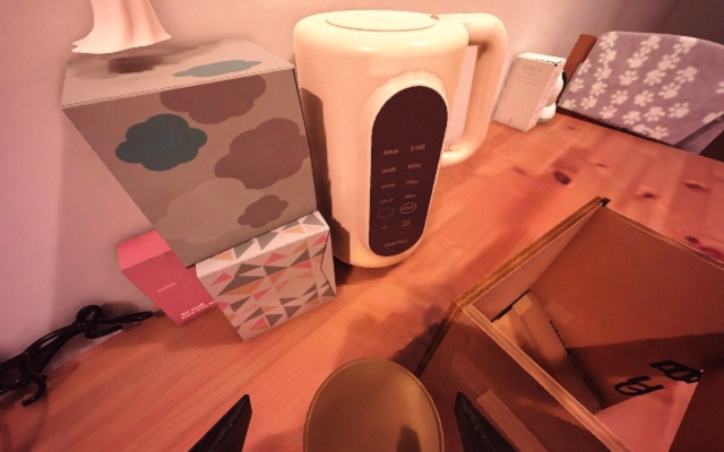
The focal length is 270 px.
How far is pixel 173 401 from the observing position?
0.250m

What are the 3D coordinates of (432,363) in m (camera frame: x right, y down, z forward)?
(0.047, 0.091, 0.179)

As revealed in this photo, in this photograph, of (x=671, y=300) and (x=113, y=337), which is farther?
(x=113, y=337)

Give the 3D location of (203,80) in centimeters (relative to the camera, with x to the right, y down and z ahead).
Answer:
(-8.8, -8.0, 14.8)

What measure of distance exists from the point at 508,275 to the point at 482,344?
4.0 cm

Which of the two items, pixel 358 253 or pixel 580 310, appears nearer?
pixel 580 310

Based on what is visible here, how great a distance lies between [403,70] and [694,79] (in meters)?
0.782

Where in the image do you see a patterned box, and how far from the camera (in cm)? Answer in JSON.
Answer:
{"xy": [281, 288], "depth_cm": 26.2}

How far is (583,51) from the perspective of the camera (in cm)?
66.5

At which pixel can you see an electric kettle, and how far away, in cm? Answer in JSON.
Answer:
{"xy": [345, 60], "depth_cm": 18.3}

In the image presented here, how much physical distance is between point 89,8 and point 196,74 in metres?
0.087

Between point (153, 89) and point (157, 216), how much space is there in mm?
78

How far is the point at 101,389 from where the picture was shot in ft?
0.839

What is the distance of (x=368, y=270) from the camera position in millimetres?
357

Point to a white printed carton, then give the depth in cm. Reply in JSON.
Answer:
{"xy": [523, 98], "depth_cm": 61.7}

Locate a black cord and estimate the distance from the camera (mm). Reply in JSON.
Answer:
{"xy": [31, 376], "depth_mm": 236}

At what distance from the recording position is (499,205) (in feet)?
1.493

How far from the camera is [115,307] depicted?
279mm

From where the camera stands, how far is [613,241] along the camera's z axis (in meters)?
0.189

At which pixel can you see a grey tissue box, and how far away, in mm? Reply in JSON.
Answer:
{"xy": [230, 182], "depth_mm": 190}

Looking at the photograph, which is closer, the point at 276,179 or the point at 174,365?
the point at 276,179

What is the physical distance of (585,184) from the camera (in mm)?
500
